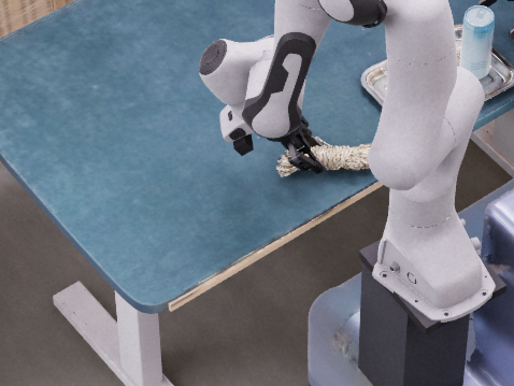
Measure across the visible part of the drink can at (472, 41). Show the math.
Actual size ≈ 5.7 cm
Opposite edges: (461, 40), (492, 43)
Size in the image = √((492 − 461)² + (43 − 40)²) = 31 px
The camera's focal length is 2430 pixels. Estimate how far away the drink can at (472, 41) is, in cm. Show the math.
Depth = focal length × actual size / size in the image = 2430 × 5.7 / 31 = 446.8 cm
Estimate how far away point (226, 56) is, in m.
4.109
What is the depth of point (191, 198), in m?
4.350
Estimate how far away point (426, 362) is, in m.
4.372
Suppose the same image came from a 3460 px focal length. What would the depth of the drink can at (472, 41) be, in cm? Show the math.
Depth = focal length × actual size / size in the image = 3460 × 5.7 / 31 = 636.2 cm
